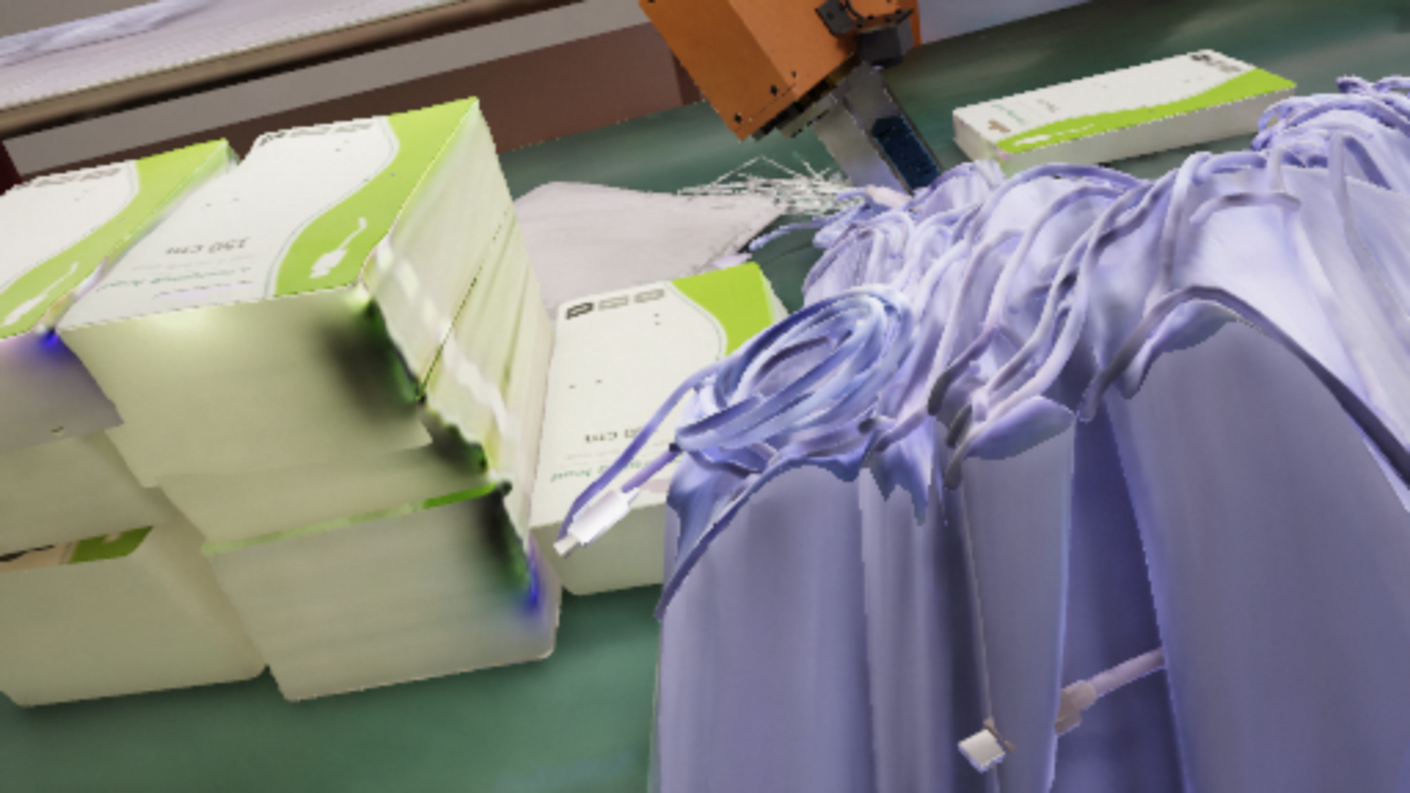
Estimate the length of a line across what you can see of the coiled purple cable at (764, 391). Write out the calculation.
Real size: about 7.9 cm
Opposite edges: (675, 436), (914, 317)
Apparent size = sqrt((914 - 675)^2 + (436 - 317)^2) = 267 px
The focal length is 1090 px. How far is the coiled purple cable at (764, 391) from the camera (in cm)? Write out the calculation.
Depth = focal length * real size / apparent size = 1090 * 7.9 / 267 = 32.3 cm
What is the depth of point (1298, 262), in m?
0.275
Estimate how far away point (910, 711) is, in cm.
25.8
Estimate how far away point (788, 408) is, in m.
0.310
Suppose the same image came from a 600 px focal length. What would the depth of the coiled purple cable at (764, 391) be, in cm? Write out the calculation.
Depth = focal length * real size / apparent size = 600 * 7.9 / 267 = 17.8 cm
